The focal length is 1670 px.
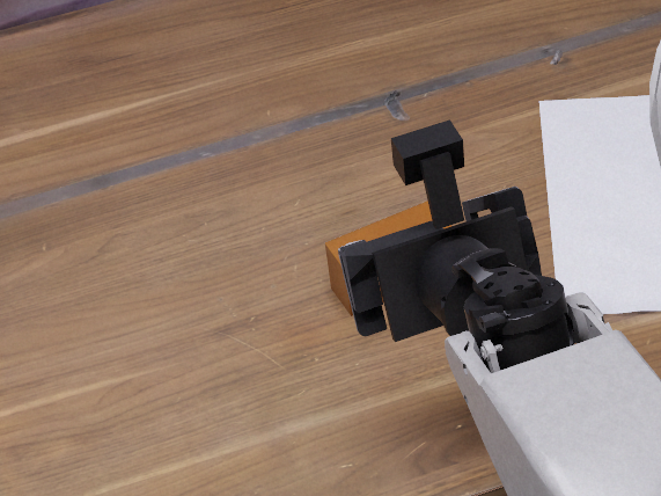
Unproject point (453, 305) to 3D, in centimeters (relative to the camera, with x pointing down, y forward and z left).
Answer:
(3.6, 106.2, -7.8)

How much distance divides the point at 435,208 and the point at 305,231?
37.8 cm

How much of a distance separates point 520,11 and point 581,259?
36.4 centimetres

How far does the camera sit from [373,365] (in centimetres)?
133.7

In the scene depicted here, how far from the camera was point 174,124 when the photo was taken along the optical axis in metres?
1.588

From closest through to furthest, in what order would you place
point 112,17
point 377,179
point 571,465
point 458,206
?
1. point 571,465
2. point 458,206
3. point 377,179
4. point 112,17

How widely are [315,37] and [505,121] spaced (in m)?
0.235

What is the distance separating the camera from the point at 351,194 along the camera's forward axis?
149.0 centimetres

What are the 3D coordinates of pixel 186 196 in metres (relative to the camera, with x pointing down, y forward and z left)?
(-0.046, 1.510, 0.129)

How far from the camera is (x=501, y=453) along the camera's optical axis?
0.966 metres

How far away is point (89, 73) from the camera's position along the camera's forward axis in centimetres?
166.0

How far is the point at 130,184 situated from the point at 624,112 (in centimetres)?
45.7

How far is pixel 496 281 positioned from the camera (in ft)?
3.318

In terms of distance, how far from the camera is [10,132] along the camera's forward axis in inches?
63.13

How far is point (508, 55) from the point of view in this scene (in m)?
1.614

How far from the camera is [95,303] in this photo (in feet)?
4.663

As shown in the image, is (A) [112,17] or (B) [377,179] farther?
(A) [112,17]

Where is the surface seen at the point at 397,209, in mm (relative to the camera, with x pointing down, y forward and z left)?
(-34, 1469, -59)

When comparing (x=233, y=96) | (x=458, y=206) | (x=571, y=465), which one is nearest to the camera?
(x=571, y=465)

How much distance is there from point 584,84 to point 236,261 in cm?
38.2

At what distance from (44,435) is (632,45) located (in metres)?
0.681

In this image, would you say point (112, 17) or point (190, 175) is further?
point (112, 17)

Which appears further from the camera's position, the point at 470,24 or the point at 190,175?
the point at 470,24
